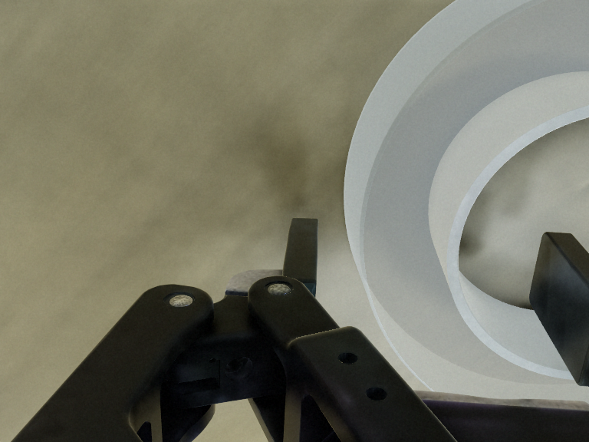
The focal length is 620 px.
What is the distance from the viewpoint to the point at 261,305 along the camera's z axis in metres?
0.115

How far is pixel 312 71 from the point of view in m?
0.168

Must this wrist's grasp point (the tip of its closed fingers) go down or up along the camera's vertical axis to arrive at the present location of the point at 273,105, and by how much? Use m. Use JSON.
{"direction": "up", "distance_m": 0.040}

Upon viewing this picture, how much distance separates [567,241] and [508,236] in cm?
3.3

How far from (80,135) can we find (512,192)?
0.414ft

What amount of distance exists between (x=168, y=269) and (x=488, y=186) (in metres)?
0.100

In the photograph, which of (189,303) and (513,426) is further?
(189,303)

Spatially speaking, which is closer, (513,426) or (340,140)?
(513,426)

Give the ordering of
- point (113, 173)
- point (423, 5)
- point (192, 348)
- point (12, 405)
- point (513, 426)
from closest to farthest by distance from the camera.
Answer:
1. point (513, 426)
2. point (192, 348)
3. point (423, 5)
4. point (113, 173)
5. point (12, 405)

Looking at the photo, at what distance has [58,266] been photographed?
0.197m

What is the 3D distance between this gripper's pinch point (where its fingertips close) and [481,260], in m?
0.031

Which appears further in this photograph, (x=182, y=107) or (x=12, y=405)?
(x=12, y=405)

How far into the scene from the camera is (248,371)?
0.121 m

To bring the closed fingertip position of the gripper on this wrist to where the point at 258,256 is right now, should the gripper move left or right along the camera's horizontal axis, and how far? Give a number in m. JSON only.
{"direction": "left", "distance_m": 0.046}

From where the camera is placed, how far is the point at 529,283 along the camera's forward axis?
0.194 metres

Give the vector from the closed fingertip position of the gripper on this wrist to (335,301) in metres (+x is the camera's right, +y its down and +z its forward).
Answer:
(-0.022, 0.018, 0.029)

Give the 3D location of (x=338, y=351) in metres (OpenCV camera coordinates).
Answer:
(0.007, 0.020, 0.095)

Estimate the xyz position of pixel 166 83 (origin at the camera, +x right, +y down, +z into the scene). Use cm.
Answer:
(-3.5, -3.8, 17.1)

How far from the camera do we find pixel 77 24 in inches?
6.51

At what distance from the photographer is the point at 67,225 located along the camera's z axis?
191mm

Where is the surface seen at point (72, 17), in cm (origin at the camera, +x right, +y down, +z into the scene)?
(-5.9, -5.4, 16.5)

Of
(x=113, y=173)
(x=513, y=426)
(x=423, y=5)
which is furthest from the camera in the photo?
(x=113, y=173)

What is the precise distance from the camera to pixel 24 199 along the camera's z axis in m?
0.188

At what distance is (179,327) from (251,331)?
0.049 ft

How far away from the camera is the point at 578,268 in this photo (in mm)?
140

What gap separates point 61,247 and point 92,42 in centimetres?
6.5

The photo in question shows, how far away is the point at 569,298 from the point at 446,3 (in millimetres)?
79
